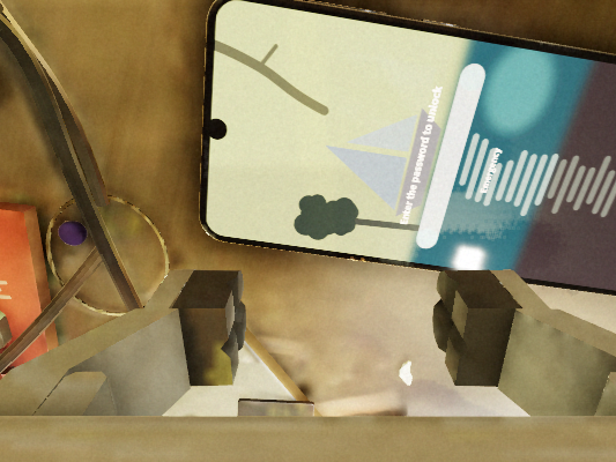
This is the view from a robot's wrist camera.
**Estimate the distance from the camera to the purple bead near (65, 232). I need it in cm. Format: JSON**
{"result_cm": 14.0}

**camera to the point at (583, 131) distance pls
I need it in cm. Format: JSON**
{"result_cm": 11.7}

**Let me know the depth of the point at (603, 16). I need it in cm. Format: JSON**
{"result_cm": 11.5}

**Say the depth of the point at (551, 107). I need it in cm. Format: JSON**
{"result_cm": 11.5}

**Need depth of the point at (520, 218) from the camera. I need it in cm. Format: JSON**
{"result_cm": 12.9}

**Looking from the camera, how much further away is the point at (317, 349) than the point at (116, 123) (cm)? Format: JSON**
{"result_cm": 3.3}

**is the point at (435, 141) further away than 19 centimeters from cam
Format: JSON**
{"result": false}

